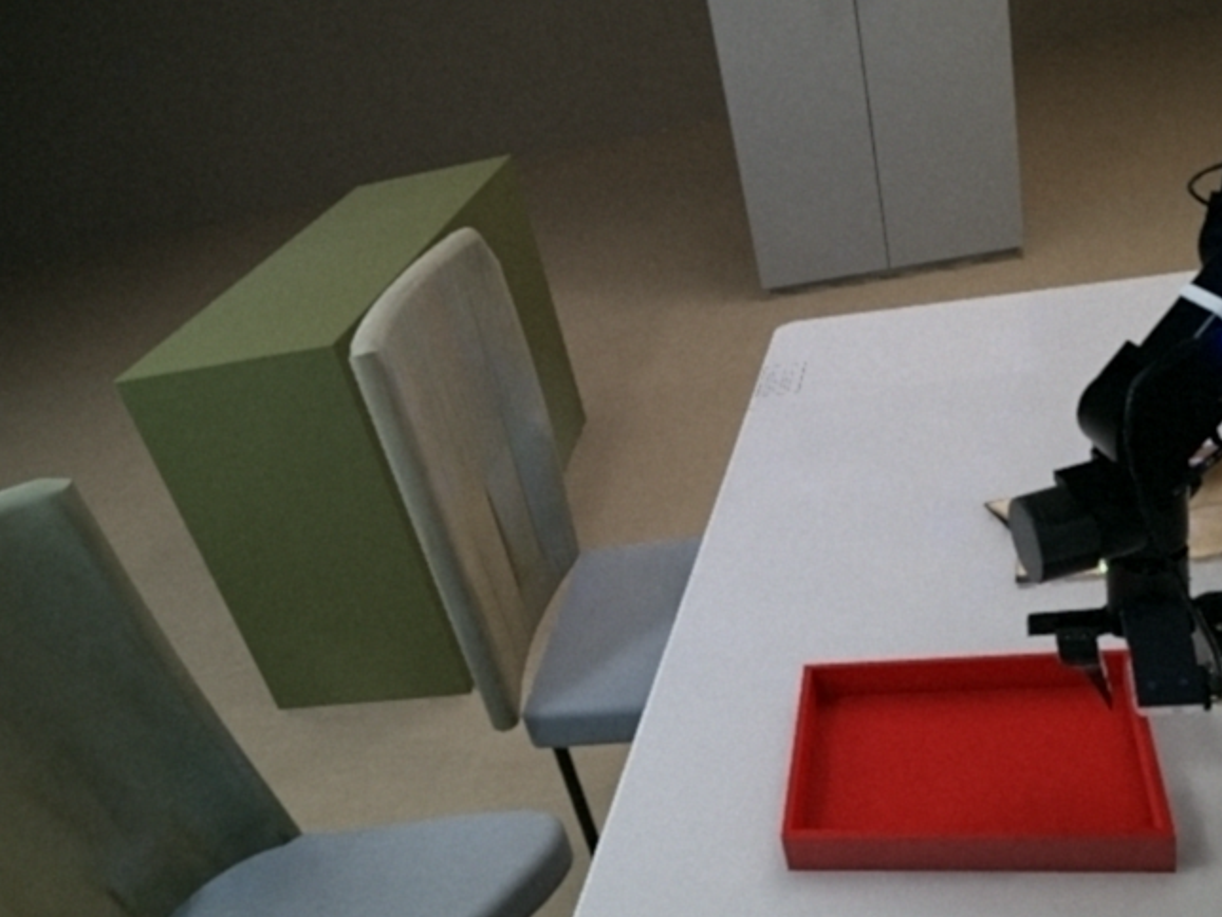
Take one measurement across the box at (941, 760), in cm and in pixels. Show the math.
Actual size: about 29.0 cm
Endpoints: (791, 760), (1157, 760)
Apparent size = 1157 - 791 = 366 px
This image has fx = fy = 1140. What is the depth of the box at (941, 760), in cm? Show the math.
Depth = focal length * actual size / apparent size = 1140 * 29.0 / 366 = 90.3 cm
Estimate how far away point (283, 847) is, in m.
1.512
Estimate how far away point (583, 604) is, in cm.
184.0
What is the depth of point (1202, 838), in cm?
86.3
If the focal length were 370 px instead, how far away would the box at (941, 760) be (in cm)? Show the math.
Depth = focal length * actual size / apparent size = 370 * 29.0 / 366 = 29.3 cm
